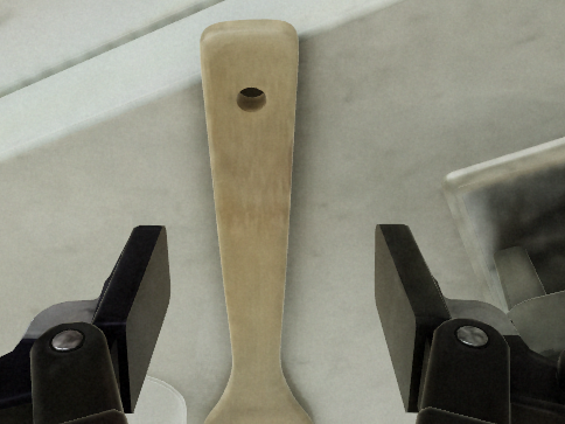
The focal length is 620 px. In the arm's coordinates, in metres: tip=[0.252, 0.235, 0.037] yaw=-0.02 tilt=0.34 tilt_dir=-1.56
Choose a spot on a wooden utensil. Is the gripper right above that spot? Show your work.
Wooden utensil: at (241, 203)
Going straight down, the gripper lands at: (271, 148)
Gap right in the image ≈ -0.010 m
Gap up in the image ≈ -0.022 m
Image right, in the arm's axes = (cos(yaw), sin(yaw)) = (cos(-0.02), sin(-0.02)) = (1.000, -0.020)
Image up, in the arm's axes = (-sin(yaw), cos(yaw)) = (0.020, 1.000)
Move = gap right × image right + gap up × image up = -0.010 × (1.000, -0.020) + (-0.022) × (0.020, 1.000) = (-0.010, -0.022) m
New position = tip + move = (0.252, 0.235) + (-0.010, -0.022) = (0.242, 0.213) m
Distance to move = √((-0.010)² + (-0.022)²) = 0.024 m
Lined up (within 0.02 m)? 0.024 ≥ 0.02, so no
